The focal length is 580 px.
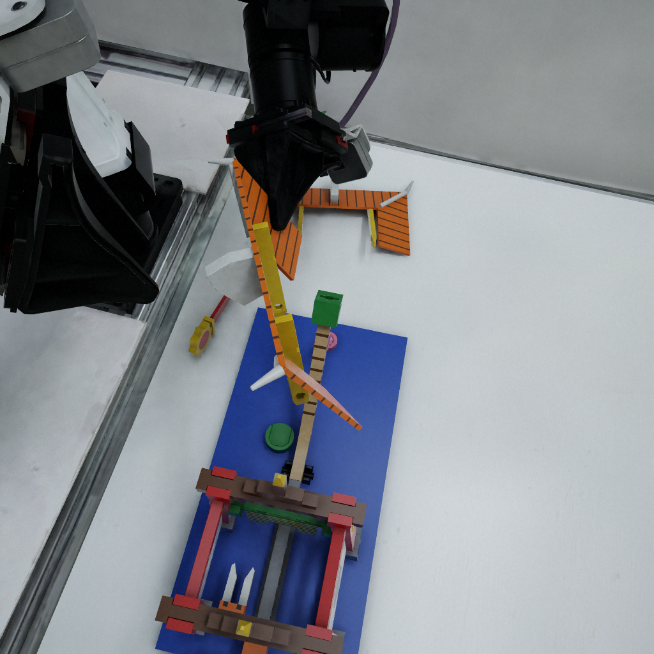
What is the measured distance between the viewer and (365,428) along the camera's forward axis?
2.108 ft

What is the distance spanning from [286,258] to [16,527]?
38.9 centimetres

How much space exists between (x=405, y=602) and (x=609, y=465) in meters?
0.274

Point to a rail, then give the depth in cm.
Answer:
(274, 561), 55.2 cm

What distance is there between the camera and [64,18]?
0.240 metres

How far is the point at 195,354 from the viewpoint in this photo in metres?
0.662

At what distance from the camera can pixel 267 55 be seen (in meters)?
0.514

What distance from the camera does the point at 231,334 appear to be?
70.3 centimetres

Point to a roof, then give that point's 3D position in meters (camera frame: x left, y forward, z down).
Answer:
[245, 278], at (0.056, 0.403, -0.034)

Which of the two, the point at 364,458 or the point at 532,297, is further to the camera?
the point at 532,297

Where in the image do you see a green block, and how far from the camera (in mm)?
(323, 317), 537 mm

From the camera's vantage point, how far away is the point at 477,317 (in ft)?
2.393

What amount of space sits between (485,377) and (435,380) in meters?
0.060

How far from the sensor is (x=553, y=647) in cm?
56.2

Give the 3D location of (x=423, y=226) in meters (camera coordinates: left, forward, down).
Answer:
(-0.131, 0.792, -0.136)

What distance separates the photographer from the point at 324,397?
0.363 m

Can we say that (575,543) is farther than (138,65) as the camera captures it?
No

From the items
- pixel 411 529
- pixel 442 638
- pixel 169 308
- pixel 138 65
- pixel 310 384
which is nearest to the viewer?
pixel 310 384

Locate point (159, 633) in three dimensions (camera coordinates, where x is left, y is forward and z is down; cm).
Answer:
(15.5, 54.1, 28.4)

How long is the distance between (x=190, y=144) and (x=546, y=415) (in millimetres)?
598
